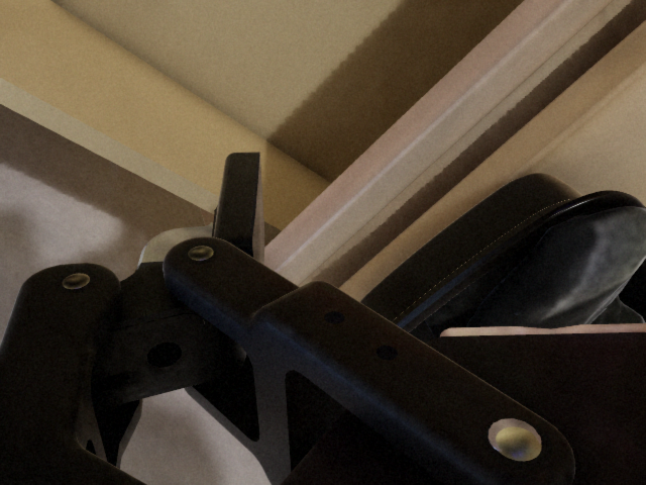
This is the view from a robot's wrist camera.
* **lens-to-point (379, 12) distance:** 0.465 meters
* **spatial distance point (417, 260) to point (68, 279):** 0.222 meters
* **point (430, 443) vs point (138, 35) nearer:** Point (430, 443)
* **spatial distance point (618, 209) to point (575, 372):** 0.192 meters
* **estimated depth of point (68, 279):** 0.108 meters
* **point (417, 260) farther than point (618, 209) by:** 0.049 meters
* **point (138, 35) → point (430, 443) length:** 0.394 meters
